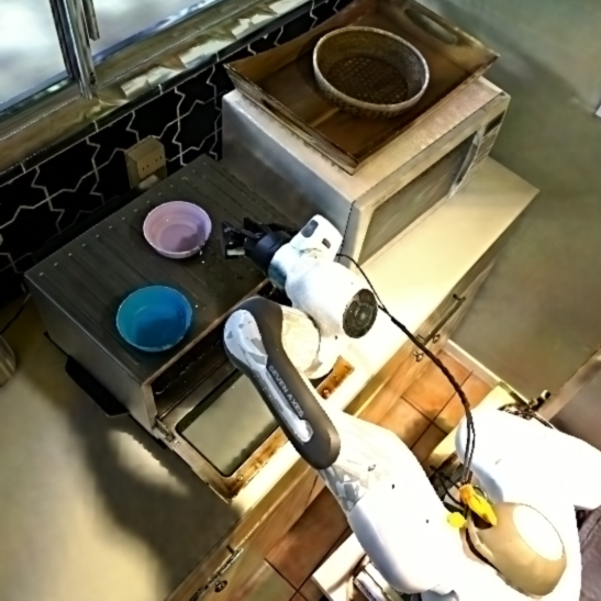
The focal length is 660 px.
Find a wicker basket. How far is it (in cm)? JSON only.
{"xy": [393, 86], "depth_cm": 143.8}
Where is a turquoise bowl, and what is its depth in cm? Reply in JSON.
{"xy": [138, 315], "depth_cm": 109.1}
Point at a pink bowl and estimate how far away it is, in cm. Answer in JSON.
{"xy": [192, 227], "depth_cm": 121.1}
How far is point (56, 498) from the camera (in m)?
1.151
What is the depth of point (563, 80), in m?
1.537
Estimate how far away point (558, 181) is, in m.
1.717
